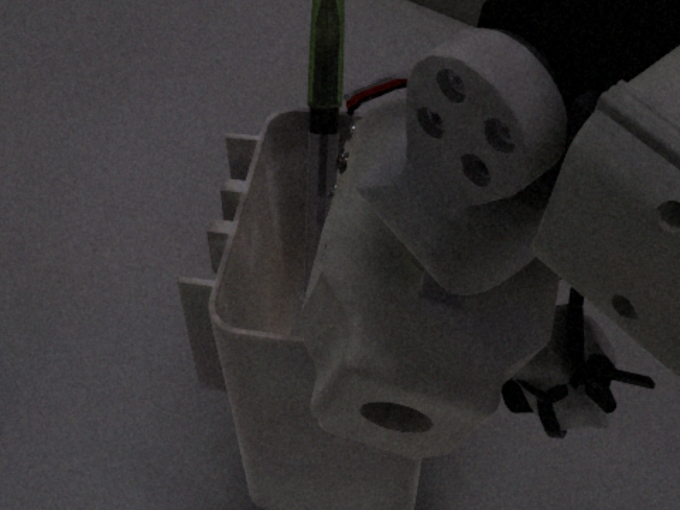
(1) Tell me the distance between the spot at pixel 489,6 and the spot at pixel 19,182. I need it in centimeters. No need to be exact. Spell it out.
Solution: Thirty-seven centimetres.
(2) Let me know the depth of the spot at pixel 489,6. I need it in centimeters. No need to be exact. Spell it out.
Solution: Seventeen centimetres.
(3) What's the depth of the spot at pixel 19,182 in this frame? I need it in centimeters. No need to be exact. Spell it out.
Solution: Fifty-one centimetres.
(4) Which lies at the greater depth: the spot at pixel 624,447 or the spot at pixel 69,238?
Solution: The spot at pixel 69,238.
(5) Say which is more distant from the camera: the spot at pixel 405,458 or the spot at pixel 364,44.
Solution: The spot at pixel 364,44.
(6) How far away from the viewer does the spot at pixel 615,4 sit? I need it in centimeters. No need to be exact. Spell it out.
Solution: Seventeen centimetres.
